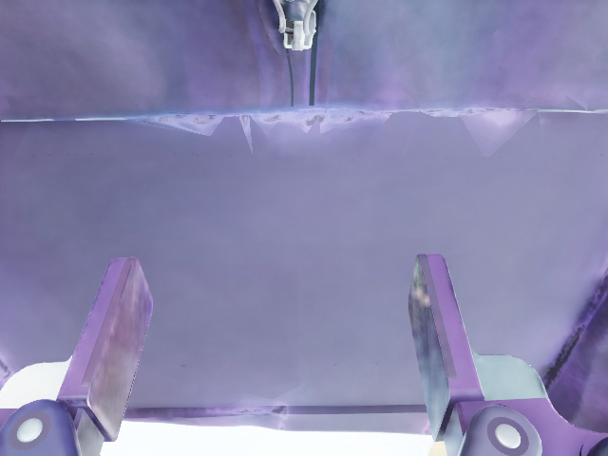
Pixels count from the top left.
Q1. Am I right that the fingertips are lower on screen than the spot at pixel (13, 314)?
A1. No

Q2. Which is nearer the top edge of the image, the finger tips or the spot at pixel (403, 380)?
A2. The finger tips

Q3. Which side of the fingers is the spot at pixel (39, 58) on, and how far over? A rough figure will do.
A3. Left 3 inches

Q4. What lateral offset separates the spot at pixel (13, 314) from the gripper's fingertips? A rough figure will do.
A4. Left 5 inches

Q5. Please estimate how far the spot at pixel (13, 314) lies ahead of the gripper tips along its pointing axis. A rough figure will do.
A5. About 2 inches

